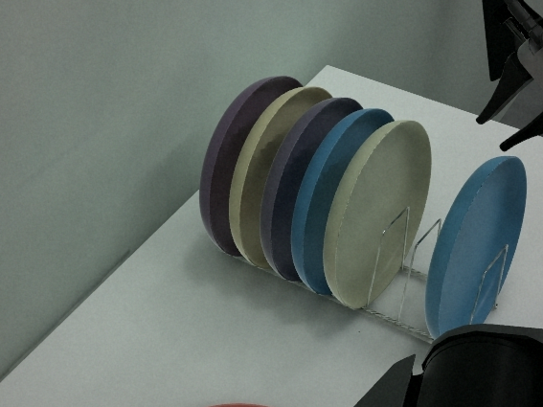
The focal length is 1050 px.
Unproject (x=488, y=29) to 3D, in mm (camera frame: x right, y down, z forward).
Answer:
(380, -305, 1840)

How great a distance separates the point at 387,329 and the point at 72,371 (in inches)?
12.47

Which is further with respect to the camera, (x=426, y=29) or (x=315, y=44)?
(x=426, y=29)

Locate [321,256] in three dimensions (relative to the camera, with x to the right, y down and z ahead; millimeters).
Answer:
(51, 54, 1087)

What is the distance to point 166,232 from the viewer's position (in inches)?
46.17

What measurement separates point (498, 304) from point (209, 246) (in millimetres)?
317

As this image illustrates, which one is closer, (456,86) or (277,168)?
(277,168)

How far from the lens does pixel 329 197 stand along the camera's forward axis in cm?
106.3

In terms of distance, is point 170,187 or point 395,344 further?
point 170,187

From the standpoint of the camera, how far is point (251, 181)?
1.063m

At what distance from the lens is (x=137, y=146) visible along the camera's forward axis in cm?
107.6

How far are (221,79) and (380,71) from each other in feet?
1.856

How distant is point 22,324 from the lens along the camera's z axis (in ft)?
3.266

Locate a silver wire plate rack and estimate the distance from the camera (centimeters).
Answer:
[370, 314], 108.0 centimeters

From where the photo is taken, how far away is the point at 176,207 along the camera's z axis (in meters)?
1.206

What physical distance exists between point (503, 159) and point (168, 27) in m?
0.353

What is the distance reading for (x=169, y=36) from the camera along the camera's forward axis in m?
1.057

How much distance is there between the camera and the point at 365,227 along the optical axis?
107.1 centimetres
